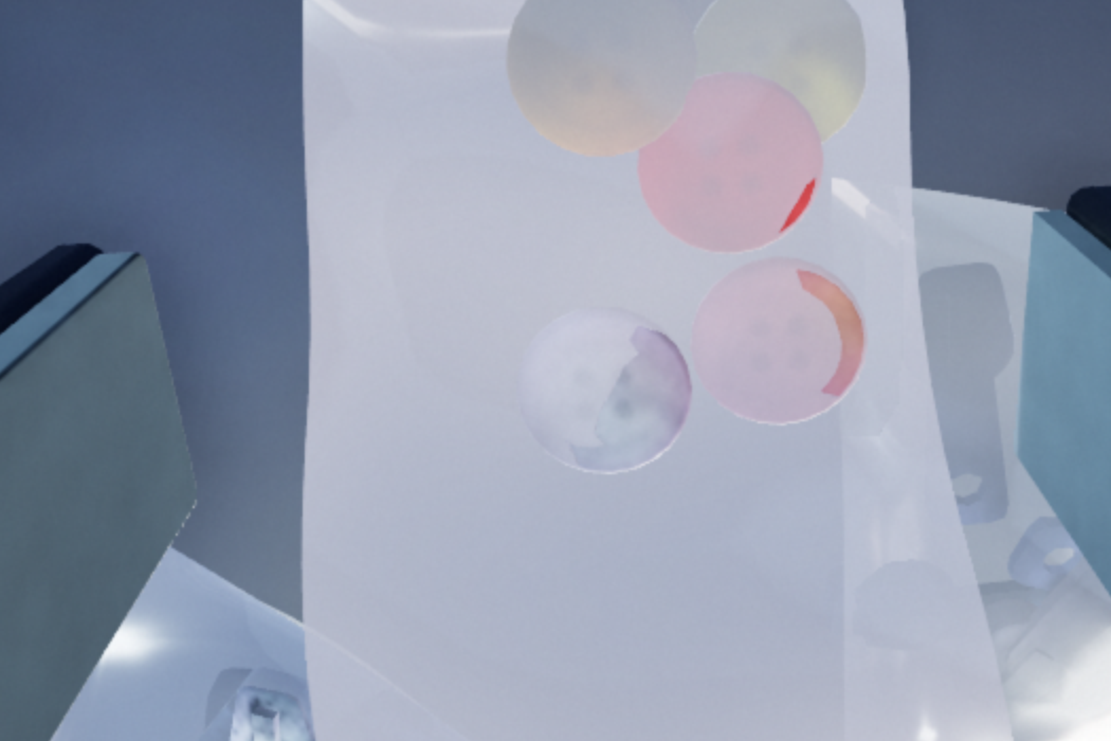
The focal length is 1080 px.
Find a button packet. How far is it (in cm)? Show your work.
Position in the image: (563, 403)
Edges: (311, 338), (922, 317)
Span in the image = √((922 - 311)² + (338 - 317)²) = 611 px
Real span ≈ 5.2 cm
Depth = focal length × real span / span in the image = 1080 × 5.2 / 611 = 9.2 cm
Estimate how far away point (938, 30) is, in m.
0.10
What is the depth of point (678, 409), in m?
0.09
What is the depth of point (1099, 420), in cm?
6.9
